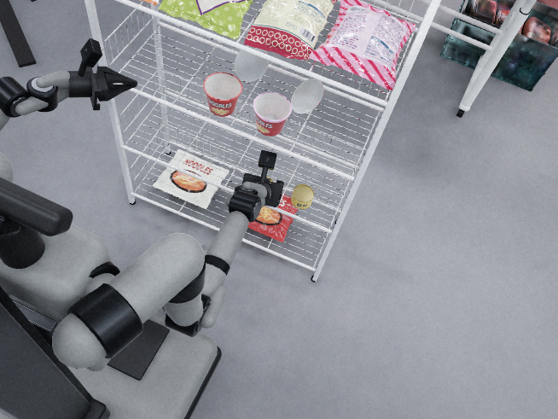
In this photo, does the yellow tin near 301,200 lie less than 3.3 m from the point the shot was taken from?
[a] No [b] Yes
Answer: [b] Yes
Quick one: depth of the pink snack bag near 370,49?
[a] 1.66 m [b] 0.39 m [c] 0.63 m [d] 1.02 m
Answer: [d] 1.02 m
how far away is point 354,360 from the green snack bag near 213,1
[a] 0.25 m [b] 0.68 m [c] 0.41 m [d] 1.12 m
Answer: [d] 1.12 m
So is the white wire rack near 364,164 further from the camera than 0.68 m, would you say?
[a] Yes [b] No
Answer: [a] Yes
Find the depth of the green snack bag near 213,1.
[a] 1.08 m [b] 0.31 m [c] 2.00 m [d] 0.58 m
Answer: [a] 1.08 m
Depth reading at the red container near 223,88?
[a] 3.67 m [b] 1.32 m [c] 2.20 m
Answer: [b] 1.32 m
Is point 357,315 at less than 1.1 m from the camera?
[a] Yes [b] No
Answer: [b] No
